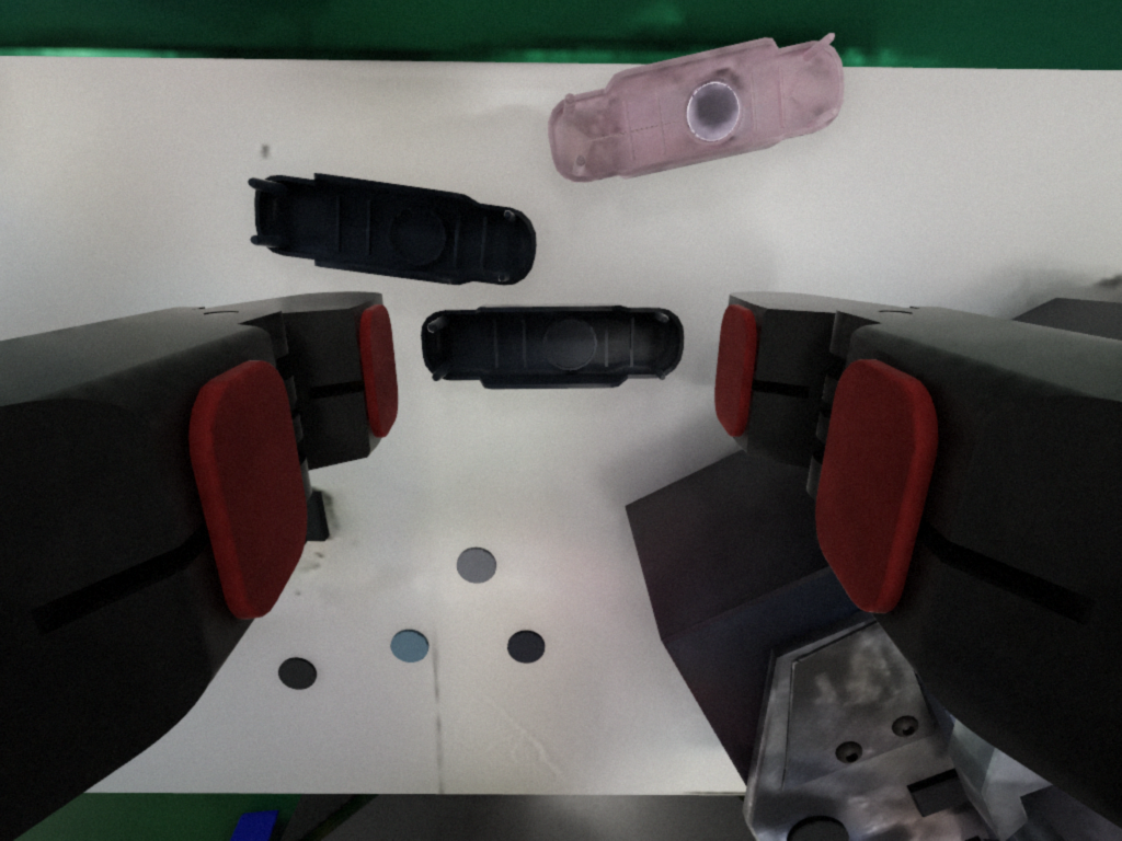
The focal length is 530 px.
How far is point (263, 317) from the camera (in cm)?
9.9
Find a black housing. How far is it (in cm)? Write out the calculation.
Location: (393, 244)
Opposite edges: (254, 210), (535, 250)
Apparent size = sqrt((535 - 254)^2 + (250 - 210)^2) = 284 px
Physical size ≈ 9.2 cm
Distance = focal length * physical size / apparent size = 530 * 9.2 / 284 = 17.2 cm
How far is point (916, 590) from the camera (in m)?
0.07
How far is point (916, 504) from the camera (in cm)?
6.5
